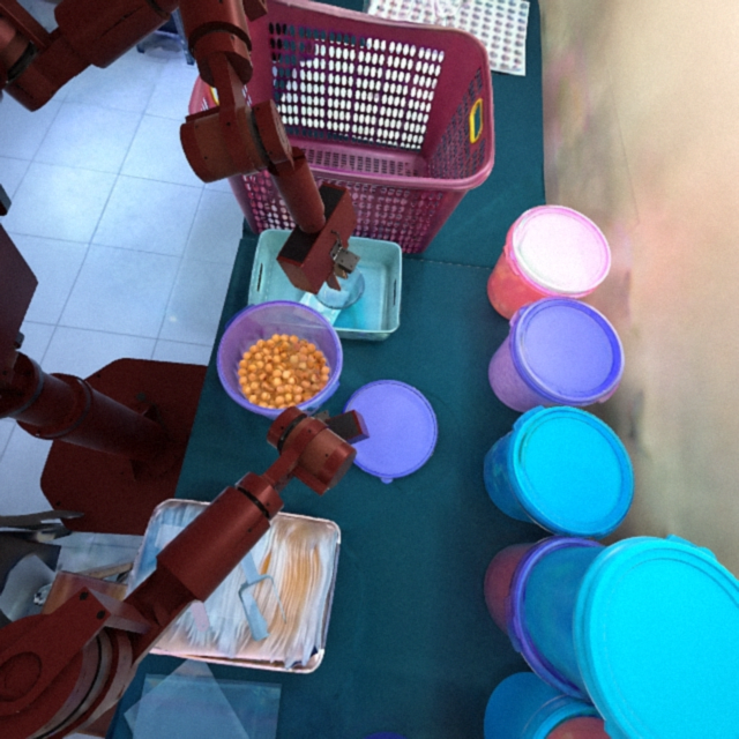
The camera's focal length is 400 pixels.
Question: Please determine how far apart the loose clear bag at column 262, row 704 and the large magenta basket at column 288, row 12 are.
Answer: Around 1.33m

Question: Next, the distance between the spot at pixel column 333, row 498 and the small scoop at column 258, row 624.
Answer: Around 0.24m

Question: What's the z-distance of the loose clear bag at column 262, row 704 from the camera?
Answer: Around 0.66m

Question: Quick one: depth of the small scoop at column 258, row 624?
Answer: Around 0.63m

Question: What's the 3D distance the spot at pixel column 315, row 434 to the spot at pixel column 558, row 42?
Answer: Around 1.56m

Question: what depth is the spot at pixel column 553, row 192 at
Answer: Around 1.23m

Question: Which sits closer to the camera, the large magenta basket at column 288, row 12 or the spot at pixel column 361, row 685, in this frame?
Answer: The spot at pixel column 361, row 685

